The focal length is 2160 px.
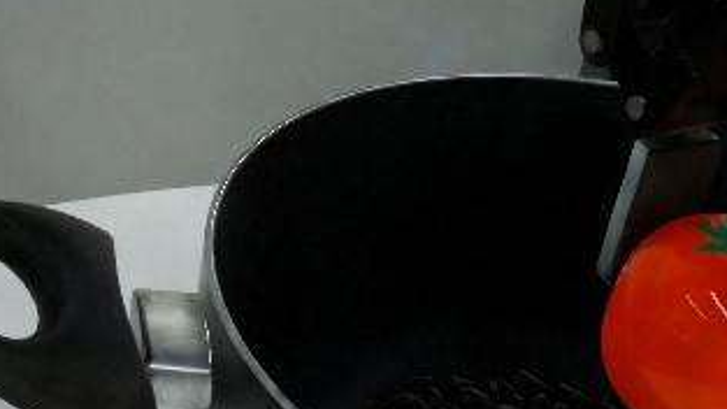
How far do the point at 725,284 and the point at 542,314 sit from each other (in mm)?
241

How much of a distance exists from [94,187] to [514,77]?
1114 millimetres

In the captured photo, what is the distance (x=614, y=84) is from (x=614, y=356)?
0.651ft

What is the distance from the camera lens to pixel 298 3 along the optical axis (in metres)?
1.641

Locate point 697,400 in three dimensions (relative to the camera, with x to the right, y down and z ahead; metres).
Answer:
(0.069, 0.041, 0.444)

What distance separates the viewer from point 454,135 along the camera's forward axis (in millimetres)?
641

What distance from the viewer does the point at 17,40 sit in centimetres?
165.6

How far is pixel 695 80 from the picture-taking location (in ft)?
1.468

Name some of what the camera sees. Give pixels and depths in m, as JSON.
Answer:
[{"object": "toy tomato", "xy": [679, 368], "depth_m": 0.445}]

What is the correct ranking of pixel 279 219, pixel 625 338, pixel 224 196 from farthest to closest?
1. pixel 279 219
2. pixel 224 196
3. pixel 625 338

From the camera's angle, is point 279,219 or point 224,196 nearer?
point 224,196

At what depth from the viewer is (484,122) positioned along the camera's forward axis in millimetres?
642

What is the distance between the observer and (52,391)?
0.463 metres

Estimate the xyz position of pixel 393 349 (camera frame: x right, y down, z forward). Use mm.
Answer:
(9, 45, 668)

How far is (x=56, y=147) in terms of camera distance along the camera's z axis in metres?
1.703

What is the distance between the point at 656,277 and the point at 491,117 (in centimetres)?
19.5

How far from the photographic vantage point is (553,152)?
655 mm
